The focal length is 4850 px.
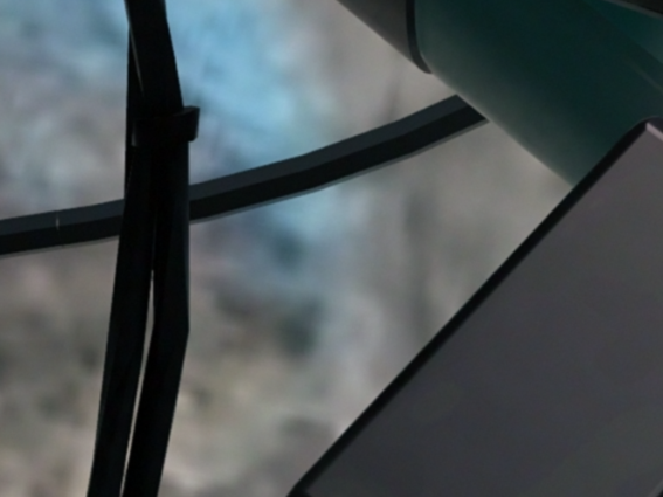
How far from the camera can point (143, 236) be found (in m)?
0.605

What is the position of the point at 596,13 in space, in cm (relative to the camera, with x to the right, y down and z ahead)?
(2.7, -2.4, 50.2)

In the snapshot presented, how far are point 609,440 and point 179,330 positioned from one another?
175 millimetres

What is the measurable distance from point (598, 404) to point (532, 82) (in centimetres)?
7.7

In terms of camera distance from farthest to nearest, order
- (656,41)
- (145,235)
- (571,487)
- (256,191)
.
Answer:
(256,191)
(145,235)
(656,41)
(571,487)

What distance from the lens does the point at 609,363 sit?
0.444 metres

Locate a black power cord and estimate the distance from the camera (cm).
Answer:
(366, 159), 76.7 cm

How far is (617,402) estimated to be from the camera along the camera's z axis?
1.451 feet

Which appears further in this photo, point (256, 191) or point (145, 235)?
point (256, 191)

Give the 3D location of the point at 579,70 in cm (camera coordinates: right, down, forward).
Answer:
(2.6, -1.9, 50.5)

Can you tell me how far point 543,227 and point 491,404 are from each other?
20mm

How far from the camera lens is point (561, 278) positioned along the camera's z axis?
448mm

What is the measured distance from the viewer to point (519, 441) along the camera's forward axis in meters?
0.440

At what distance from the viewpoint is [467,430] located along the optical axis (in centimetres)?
44.0

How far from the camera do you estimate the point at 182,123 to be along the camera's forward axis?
0.599m

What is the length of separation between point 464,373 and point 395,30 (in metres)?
0.094

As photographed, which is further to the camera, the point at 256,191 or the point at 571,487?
the point at 256,191

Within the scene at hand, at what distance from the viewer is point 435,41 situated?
52.3cm
